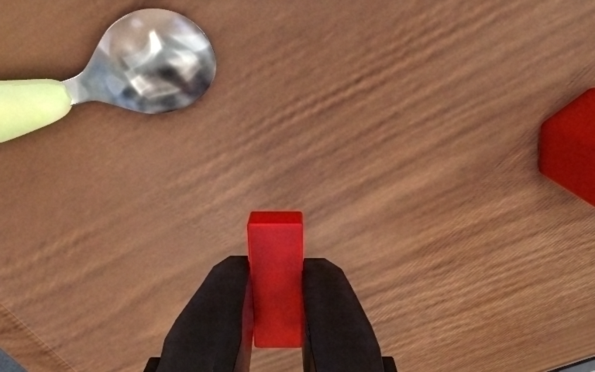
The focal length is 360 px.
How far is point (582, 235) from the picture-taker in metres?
0.162

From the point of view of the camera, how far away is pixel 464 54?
0.132 meters

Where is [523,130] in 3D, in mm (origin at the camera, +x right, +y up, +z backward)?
(89, 22, -143)

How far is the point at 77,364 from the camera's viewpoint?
19.8 centimetres

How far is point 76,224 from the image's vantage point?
0.162 metres

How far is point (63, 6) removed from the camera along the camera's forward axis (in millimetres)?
127

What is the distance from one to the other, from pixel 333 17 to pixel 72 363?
0.218 meters

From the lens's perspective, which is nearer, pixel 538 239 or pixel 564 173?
pixel 564 173

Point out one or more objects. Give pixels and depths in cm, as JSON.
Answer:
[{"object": "spoon", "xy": [134, 71], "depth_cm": 12.3}]

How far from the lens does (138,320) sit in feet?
0.607

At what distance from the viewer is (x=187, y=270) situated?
172mm

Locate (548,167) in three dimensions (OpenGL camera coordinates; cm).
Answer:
(9.8, 0.7, -14.1)

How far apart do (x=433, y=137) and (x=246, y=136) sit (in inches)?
2.94

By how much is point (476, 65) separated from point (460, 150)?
0.108ft

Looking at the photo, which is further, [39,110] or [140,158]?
[140,158]

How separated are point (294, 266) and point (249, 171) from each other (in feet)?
0.178

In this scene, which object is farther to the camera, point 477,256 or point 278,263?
point 477,256

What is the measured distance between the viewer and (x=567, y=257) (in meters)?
0.167
